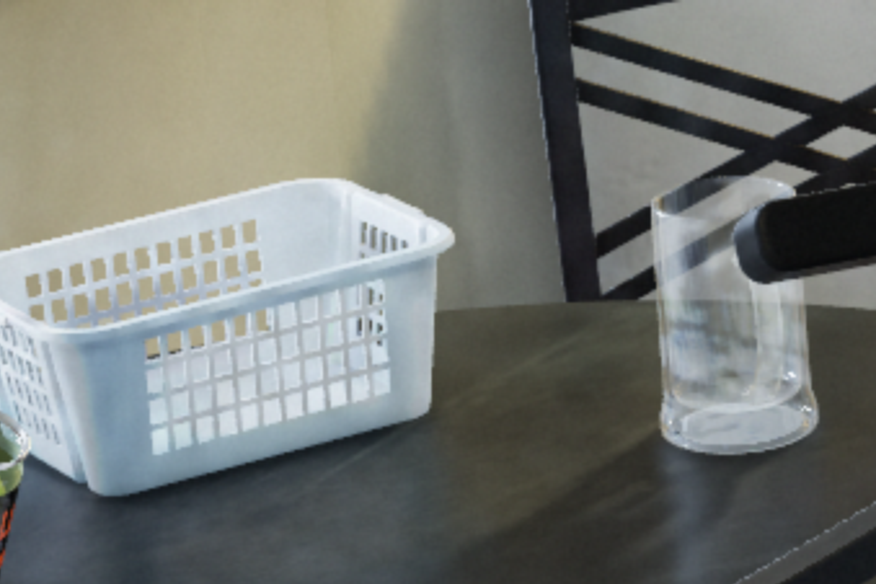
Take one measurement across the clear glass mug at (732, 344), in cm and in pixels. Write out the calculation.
True size ≈ 17.3 cm
Opposite edges: (715, 178), (743, 451)
Size in the image = √((743 − 715)² + (451 − 178)²) = 274 px
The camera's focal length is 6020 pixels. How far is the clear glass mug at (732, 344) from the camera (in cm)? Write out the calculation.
Distance from the camera = focal length × true size ÷ size in the image = 6020 × 17.3 ÷ 274 = 380.1 cm
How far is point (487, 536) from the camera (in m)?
3.581
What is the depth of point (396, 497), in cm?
366.0
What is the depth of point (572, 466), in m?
3.679
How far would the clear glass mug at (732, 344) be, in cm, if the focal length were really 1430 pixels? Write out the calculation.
Distance from the camera = focal length × true size ÷ size in the image = 1430 × 17.3 ÷ 274 = 90.3 cm
